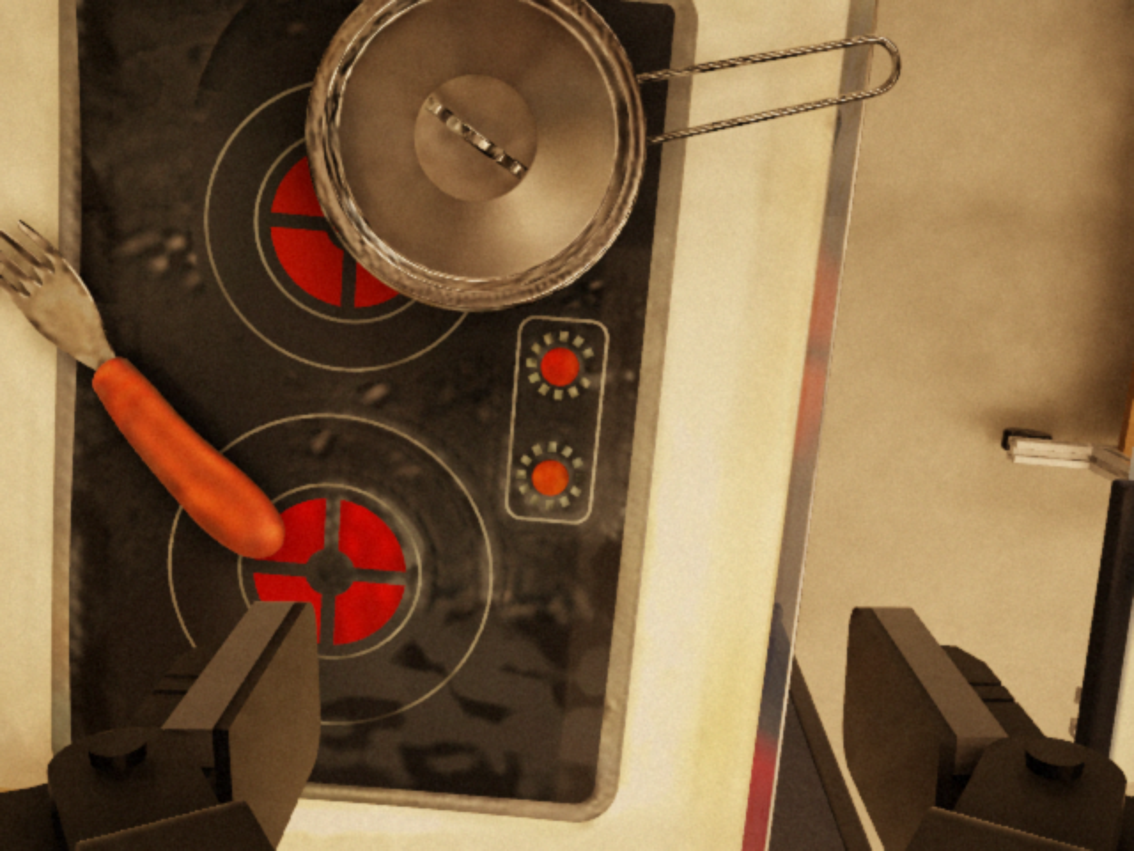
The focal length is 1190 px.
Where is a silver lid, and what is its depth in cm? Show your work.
Position in the image: (507, 133)
Edge pixels: (308, 154), (644, 154)
Span in the image = 644 - 308 = 336 px
True span ≈ 9.7 cm
Distance = focal length × true span / span in the image = 1190 × 9.7 / 336 = 34.4 cm
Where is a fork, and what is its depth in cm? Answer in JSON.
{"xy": [218, 500], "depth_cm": 37.6}
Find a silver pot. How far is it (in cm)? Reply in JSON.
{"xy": [837, 43], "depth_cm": 33.2}
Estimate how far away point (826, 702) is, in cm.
113.5
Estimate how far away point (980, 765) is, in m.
0.107
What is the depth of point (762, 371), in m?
0.387
